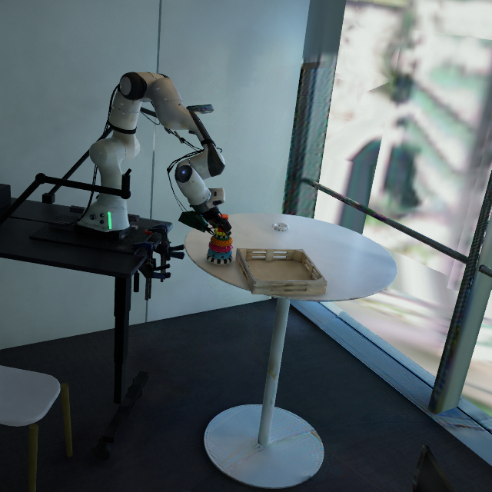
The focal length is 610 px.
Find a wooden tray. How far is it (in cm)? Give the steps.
Pixel: (294, 277)
Opposite edges: (240, 271), (319, 271)
Size in pixels = 319 − 240 = 79 px
Real size ≈ 30.2 cm
Distance = focal length × real size ÷ size in pixels = 610 × 30.2 ÷ 79 = 233.2 cm
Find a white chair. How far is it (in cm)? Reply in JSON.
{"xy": [23, 398], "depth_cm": 246.7}
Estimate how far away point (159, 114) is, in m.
2.241
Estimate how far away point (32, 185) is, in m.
2.085
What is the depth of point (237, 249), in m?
2.428
